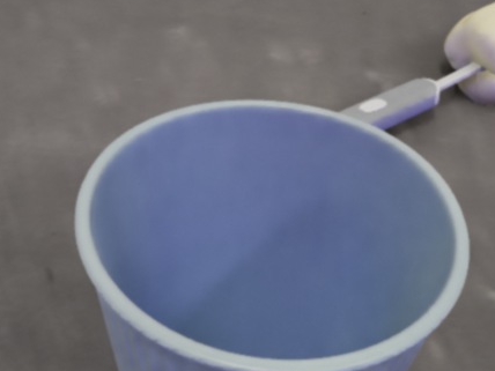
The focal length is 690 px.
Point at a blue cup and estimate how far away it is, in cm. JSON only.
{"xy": [310, 292], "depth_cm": 20.6}
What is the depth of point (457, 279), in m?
0.134
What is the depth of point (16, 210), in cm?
29.4
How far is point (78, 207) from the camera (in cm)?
14.2
